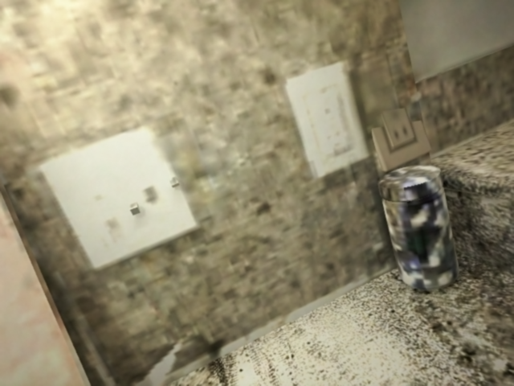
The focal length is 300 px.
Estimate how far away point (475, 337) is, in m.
0.277
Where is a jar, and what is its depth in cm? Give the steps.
Pixel: (413, 248)
Endpoints: (407, 166), (431, 290)
Apparent size = sqrt((431 - 407)^2 + (290 - 166)^2) = 126 px
True size: about 14.4 cm
Distance from the camera = focal length * true size / apparent size = 300 * 14.4 / 126 = 34.3 cm
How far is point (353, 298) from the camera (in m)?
0.381
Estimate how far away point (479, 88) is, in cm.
41.1
